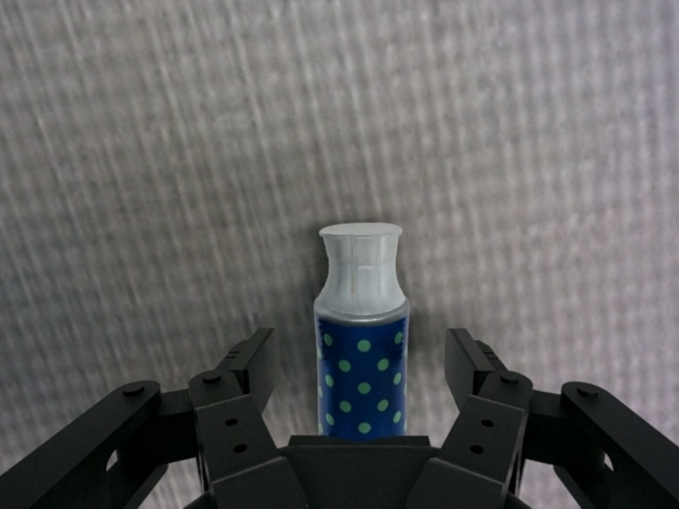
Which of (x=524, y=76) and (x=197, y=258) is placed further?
(x=197, y=258)

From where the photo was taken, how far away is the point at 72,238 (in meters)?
0.17

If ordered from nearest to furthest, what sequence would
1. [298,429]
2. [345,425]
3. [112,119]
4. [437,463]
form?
[437,463], [345,425], [112,119], [298,429]

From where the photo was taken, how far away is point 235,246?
0.17 meters

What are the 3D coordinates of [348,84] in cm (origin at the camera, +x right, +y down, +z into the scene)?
(0.4, -6.9, 15.2)

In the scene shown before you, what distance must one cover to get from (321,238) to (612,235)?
0.413ft

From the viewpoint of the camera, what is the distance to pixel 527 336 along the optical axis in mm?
166

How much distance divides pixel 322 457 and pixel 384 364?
59mm

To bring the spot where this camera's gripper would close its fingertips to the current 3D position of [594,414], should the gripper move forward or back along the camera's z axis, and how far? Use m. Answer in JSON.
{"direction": "back", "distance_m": 0.065}

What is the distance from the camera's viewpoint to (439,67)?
0.15 m

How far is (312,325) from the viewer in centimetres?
17.2

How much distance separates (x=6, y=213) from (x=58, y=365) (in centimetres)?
7.2

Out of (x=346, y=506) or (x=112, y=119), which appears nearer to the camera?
(x=346, y=506)

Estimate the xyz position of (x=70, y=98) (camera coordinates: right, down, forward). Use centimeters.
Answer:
(-10.9, -6.4, 16.1)

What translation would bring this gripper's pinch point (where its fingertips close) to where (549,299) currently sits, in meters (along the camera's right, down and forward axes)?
(0.085, -0.018, 0.012)

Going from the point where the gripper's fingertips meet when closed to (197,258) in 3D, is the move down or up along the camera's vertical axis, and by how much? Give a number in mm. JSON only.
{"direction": "up", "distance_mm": 37}

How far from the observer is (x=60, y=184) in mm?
168

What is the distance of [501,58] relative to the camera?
14.6 centimetres

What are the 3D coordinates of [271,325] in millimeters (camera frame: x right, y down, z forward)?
(-30, 32, 174)

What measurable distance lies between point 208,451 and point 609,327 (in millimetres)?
173

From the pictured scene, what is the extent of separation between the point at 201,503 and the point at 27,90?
0.18 metres

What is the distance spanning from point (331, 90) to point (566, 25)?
0.314 feet

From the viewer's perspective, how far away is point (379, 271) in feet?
0.42

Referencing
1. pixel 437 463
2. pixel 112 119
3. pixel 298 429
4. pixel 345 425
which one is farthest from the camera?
pixel 298 429

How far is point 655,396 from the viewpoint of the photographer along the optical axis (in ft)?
0.55

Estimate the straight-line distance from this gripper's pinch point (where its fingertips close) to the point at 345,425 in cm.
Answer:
2.8

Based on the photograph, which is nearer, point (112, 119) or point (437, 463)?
point (437, 463)
